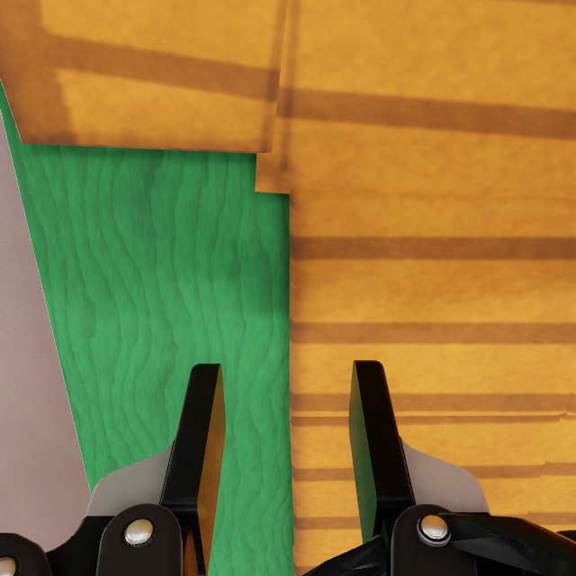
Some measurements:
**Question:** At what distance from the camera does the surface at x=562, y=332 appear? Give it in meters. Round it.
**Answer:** About 0.15 m.

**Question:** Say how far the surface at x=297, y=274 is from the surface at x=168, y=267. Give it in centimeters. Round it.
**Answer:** That's roughly 3 cm.

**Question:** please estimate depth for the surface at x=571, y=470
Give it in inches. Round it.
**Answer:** 7 in from the camera.

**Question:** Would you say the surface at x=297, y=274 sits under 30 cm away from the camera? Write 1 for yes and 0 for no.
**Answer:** 1

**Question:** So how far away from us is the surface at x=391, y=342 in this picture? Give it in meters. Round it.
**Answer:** I'd estimate 0.15 m.

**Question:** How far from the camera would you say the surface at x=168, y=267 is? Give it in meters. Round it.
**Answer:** Depth: 0.14 m.

